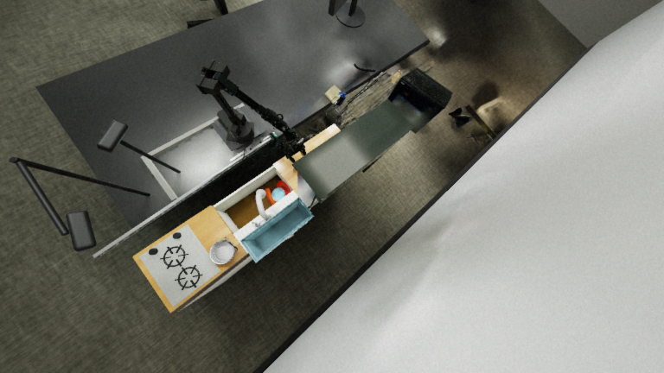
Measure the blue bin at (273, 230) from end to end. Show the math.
Physical size ≈ 26.2 cm
Edge pixels: (247, 252), (307, 207)
Apparent size = √((307 − 247)² + (252 − 207)²) = 75 px
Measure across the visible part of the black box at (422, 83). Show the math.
Physical size ≈ 37.2 cm
Edge pixels: (407, 73), (448, 102)
Apparent size = √((448 − 407)² + (102 − 73)²) = 50 px
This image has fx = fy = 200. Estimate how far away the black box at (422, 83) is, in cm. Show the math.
Depth = focal length × physical size ÷ apparent size = 200 × 37.2 ÷ 50 = 148.8 cm
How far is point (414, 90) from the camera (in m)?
1.45
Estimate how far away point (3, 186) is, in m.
1.20
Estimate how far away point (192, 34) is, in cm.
106.6
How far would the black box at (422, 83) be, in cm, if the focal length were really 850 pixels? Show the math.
Depth = focal length × physical size ÷ apparent size = 850 × 37.2 ÷ 50 = 632.4 cm
